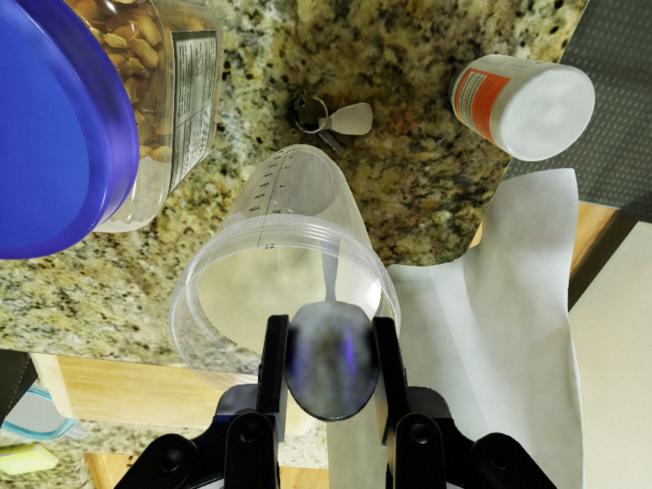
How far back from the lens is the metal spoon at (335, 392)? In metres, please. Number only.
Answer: 0.100
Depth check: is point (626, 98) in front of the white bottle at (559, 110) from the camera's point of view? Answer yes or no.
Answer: No.
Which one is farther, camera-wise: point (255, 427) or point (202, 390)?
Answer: point (202, 390)
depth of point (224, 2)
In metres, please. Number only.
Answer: 0.244
